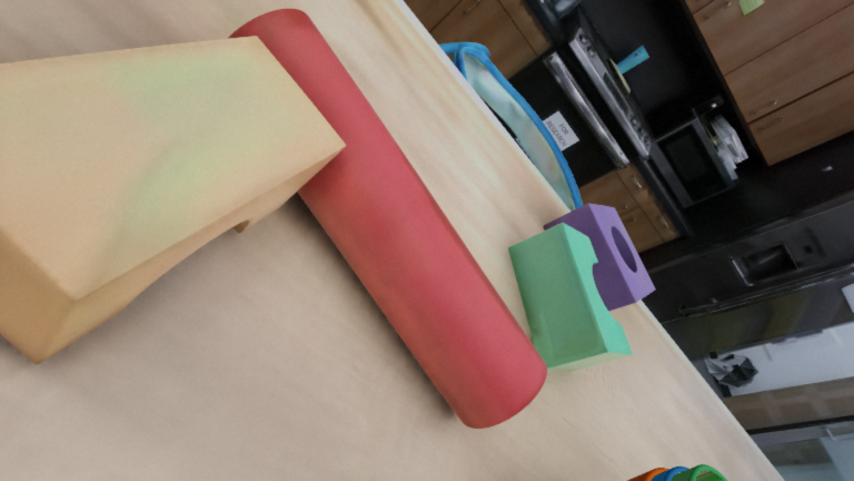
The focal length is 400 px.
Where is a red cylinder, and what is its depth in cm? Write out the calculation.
Location: (465, 365)
Edge pixels: (338, 248), (426, 187)
Size in the image = √((426 - 338)² + (248 - 187)²) = 107 px
True size ≈ 3.7 cm
Distance = focal length · true size / size in the image = 400 · 3.7 / 107 = 13.8 cm
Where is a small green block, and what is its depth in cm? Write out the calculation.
Location: (566, 308)
Edge pixels: (539, 232), (589, 367)
Size in the image = √((589 - 539)² + (367 - 232)²) = 144 px
True size ≈ 8.0 cm
Distance = focal length · true size / size in the image = 400 · 8.0 / 144 = 22.2 cm
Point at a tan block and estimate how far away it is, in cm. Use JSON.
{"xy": [98, 174], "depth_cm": 6.6}
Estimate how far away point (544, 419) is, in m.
0.201
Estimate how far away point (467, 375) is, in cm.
13.4
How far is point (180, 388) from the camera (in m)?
0.096
